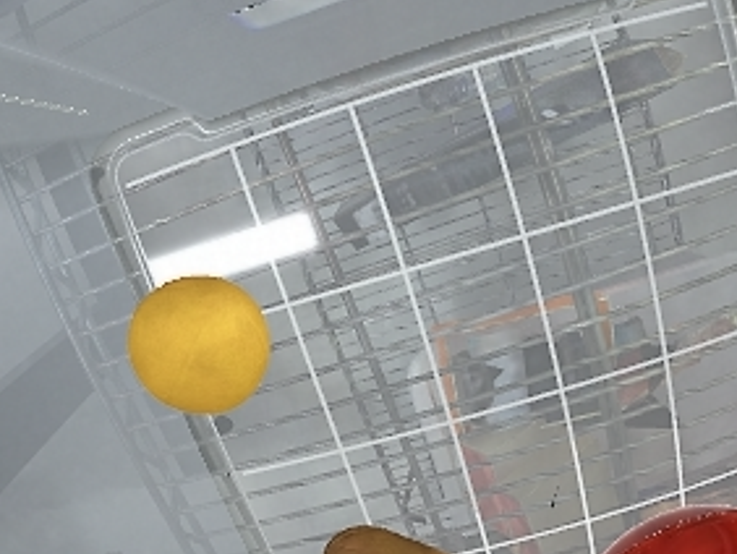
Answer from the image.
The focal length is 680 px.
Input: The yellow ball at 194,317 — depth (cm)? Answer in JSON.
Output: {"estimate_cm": 27.3}
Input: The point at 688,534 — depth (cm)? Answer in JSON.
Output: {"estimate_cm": 35.5}
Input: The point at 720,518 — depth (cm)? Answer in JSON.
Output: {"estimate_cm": 29.3}
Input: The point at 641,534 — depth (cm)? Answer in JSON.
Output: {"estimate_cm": 31.5}
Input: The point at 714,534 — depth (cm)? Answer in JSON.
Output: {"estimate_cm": 35.5}
